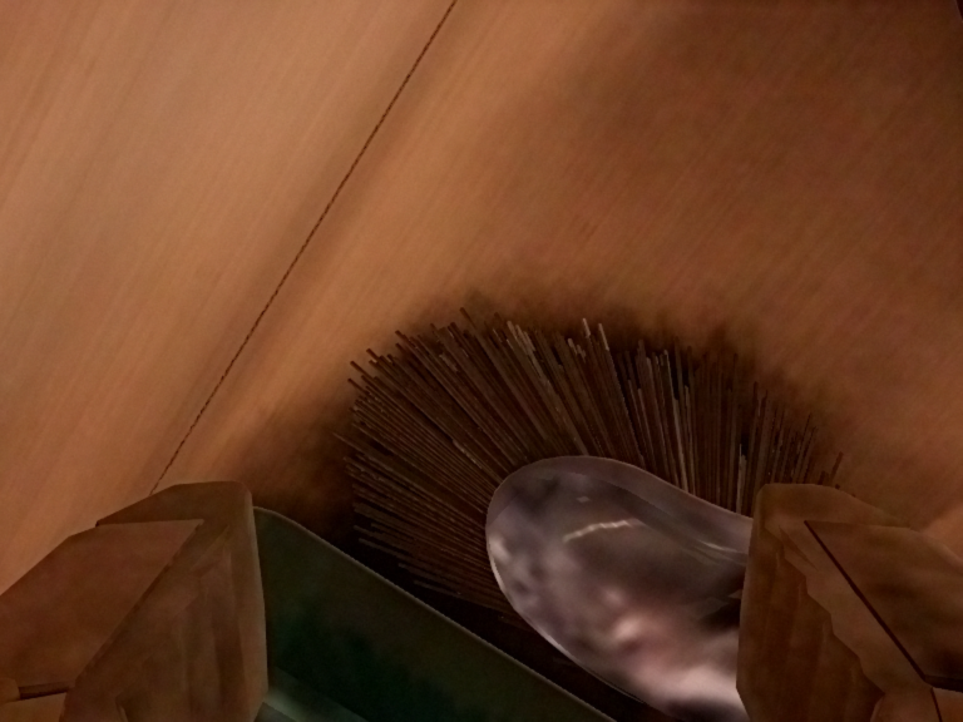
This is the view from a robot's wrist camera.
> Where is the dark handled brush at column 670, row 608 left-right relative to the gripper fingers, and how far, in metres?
About 0.030 m to the right.
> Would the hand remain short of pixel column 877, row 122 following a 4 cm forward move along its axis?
Yes
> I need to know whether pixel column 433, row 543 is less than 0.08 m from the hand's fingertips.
No
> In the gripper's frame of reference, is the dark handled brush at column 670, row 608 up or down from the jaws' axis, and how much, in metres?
The gripper should go 0.055 m down.
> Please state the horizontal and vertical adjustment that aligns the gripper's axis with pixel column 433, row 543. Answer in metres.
It's 0.011 m to the left and 0.062 m down in the gripper's frame.
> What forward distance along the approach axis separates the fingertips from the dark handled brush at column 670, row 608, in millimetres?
Approx. 51 mm.
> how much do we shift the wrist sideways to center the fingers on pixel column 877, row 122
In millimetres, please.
Around 70 mm to the right.
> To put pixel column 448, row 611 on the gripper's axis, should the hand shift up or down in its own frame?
In the gripper's frame, the vertical direction toward pixel column 448, row 611 is down.
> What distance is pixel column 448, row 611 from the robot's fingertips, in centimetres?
roughly 13.9 cm
